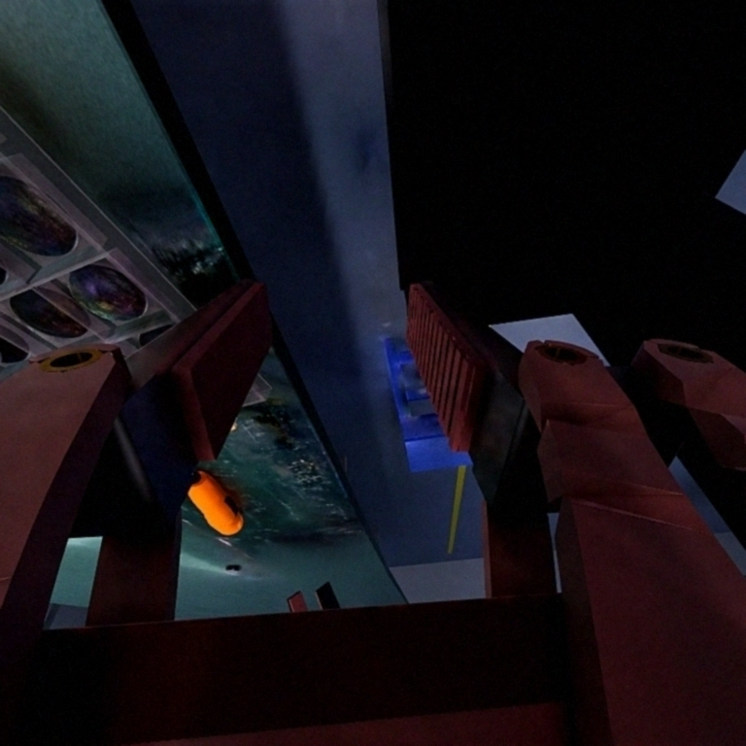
What about the spot at pixel 737,343, within 20 cm of the jaw tips? no
how far ahead of the gripper tips is the spot at pixel 215,220 along its axis
Use a full sentence. In the pointing direction, the distance still to close between the jaws and the spot at pixel 215,220 is 13.5 cm.
vertical offset of the spot at pixel 215,220 from the tool axis in the gripper's own frame? Use a full sentence. In tool coordinates, the vertical delta from the gripper's pointing axis to the spot at pixel 215,220 is 1.8 cm up.
how far forward must the claw go to be level with the spot at pixel 679,276
Use a full sentence. Moving straight along its axis, the tool tip reaches the level of the spot at pixel 679,276 after 18.1 cm.
